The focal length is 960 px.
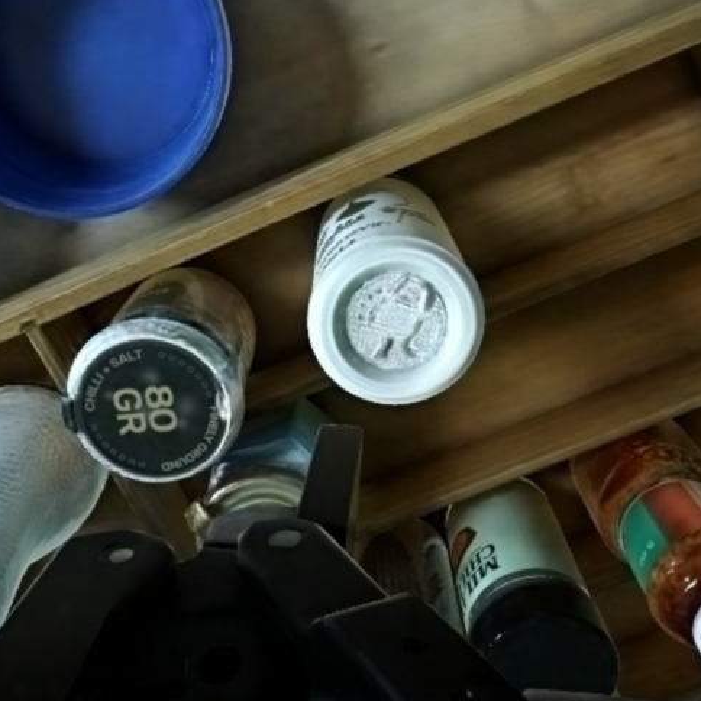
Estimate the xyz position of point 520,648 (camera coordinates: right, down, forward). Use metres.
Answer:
(0.056, 0.097, 0.307)

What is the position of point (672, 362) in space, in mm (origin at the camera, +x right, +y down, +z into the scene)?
(134, 5, 391)

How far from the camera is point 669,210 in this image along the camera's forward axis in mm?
361

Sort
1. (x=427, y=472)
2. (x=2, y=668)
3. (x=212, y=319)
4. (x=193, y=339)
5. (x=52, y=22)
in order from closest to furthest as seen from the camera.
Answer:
(x=2, y=668)
(x=193, y=339)
(x=212, y=319)
(x=52, y=22)
(x=427, y=472)

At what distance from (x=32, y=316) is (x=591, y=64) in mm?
208

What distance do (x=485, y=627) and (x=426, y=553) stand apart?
0.07 metres

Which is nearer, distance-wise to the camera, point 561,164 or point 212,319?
point 212,319

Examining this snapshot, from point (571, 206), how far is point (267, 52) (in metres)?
0.13

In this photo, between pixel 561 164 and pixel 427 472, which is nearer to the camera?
pixel 561 164

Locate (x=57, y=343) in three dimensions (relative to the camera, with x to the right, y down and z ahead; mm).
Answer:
(-106, -2, 350)

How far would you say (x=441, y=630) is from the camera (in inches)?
3.69

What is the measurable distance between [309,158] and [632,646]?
264 millimetres

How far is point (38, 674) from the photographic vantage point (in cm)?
9.2

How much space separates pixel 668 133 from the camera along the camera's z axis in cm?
36.3

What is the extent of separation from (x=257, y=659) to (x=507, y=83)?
0.28 meters

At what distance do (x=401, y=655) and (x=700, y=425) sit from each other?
344 millimetres

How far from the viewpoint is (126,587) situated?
106mm

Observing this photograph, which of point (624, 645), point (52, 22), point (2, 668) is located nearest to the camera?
point (2, 668)

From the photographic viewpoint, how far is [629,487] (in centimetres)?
34.3

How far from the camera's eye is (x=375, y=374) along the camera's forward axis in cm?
27.6

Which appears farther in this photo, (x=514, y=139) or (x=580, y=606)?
(x=514, y=139)

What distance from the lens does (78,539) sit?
11.6cm

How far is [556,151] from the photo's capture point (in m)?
0.36
